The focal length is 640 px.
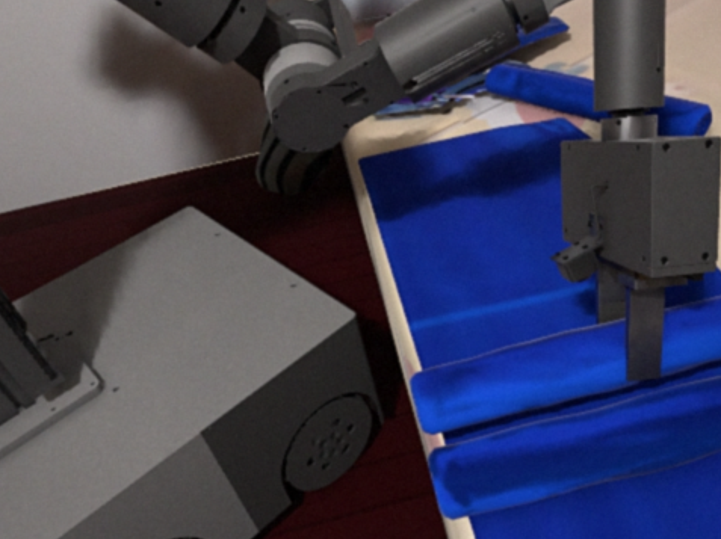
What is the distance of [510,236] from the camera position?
2.225 ft

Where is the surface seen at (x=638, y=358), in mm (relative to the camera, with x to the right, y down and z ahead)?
(200, 64, 446)

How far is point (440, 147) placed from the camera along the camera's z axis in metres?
0.854

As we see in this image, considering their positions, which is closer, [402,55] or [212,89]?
[402,55]

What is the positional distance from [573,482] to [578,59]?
2.626 feet

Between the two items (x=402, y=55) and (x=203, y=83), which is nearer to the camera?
(x=402, y=55)

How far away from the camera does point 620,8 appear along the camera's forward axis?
409 mm

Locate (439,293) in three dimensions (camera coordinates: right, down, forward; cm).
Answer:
(7.8, 2.4, 63.0)

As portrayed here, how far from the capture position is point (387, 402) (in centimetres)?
124.9

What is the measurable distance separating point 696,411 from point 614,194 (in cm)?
15.9

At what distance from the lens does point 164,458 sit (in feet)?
2.798

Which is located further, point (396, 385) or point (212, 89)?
point (212, 89)

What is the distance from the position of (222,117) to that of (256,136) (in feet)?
0.396

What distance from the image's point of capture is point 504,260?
0.649 metres

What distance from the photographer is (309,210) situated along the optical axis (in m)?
1.845

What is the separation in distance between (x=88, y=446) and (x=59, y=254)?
1167 mm

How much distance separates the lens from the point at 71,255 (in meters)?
1.897
